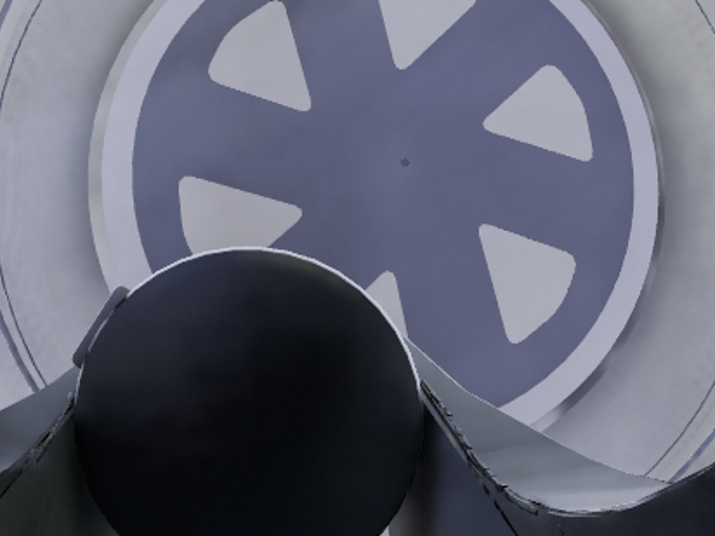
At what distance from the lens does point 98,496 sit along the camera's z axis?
98 mm

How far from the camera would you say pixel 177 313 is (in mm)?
102

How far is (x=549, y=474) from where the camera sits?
0.08 meters

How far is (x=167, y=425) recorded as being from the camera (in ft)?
0.33

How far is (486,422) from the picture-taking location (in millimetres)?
100
